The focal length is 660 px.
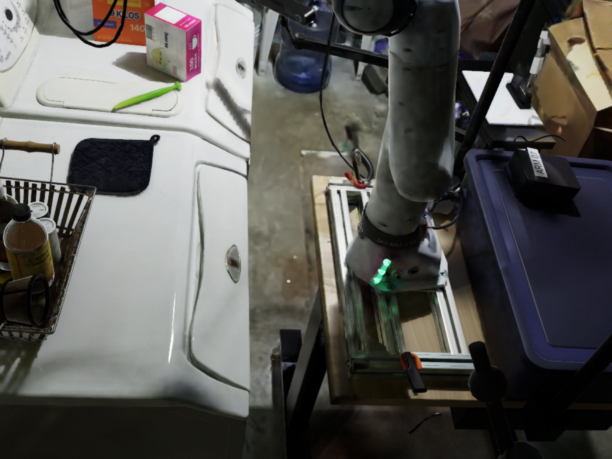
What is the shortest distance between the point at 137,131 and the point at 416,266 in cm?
70.2

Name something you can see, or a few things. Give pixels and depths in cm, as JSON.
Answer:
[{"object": "white washing machine", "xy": [233, 75], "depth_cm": 179.4}, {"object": "black pot holder", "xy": [134, 159], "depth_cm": 143.6}, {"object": "vinegar bottle", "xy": [25, 247], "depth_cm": 108.6}, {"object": "basket", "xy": [32, 146], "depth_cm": 124.0}]

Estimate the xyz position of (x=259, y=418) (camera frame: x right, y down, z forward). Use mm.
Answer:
(-145, 591, 2076)

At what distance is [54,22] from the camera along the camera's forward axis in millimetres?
1743

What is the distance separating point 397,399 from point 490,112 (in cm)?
125.1

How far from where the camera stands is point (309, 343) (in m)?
1.641

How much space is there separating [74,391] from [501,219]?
0.912 m

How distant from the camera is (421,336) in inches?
53.75

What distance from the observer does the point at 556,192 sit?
56.99 inches

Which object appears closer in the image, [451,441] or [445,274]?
[445,274]

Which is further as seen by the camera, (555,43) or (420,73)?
(555,43)

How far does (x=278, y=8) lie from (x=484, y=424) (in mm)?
1023

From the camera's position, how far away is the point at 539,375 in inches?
47.54

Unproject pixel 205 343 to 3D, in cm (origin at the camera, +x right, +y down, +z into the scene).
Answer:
(-18.4, 20.8, 121.3)

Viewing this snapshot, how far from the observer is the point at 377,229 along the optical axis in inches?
50.89

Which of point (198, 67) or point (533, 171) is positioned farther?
point (198, 67)

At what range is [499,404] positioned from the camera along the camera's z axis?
44.3 cm

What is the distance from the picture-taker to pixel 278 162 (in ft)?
9.447
